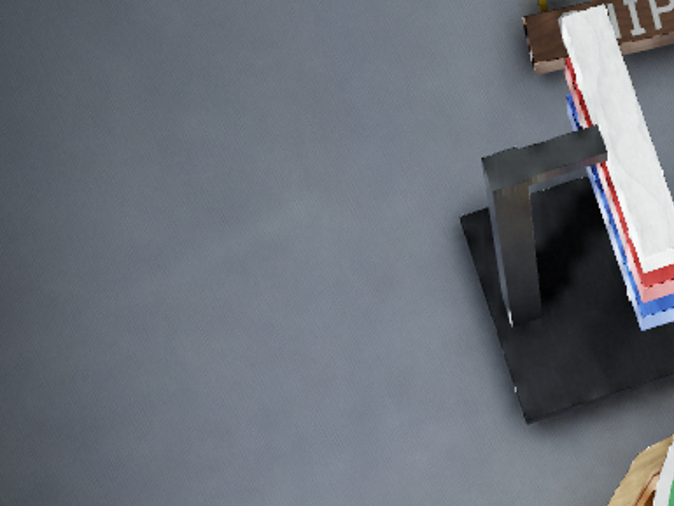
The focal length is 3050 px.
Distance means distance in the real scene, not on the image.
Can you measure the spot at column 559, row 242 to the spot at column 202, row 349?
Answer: About 143 mm, straight-line.
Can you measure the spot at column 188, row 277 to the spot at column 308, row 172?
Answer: About 62 mm, straight-line.
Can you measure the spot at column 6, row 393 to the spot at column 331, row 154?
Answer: About 155 mm, straight-line.
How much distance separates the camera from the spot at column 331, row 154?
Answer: About 1188 mm.
